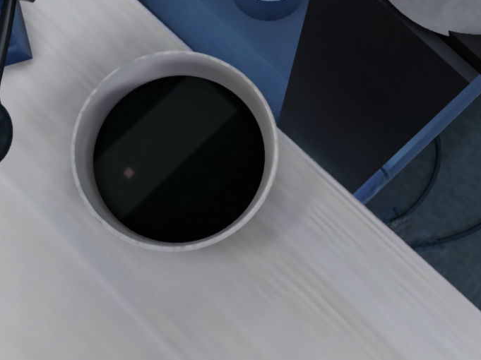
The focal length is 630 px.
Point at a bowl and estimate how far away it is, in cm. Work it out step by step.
Position in the image: (156, 178)
Edges: (70, 150), (278, 150)
Apparent size = 278 - 70 = 208 px
Physical size ~ 12.0 cm
Distance = focal length * physical size / apparent size = 630 * 12.0 / 208 = 36.3 cm
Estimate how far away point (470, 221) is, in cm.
110.6
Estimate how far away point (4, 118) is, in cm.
33.0
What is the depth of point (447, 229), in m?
1.104
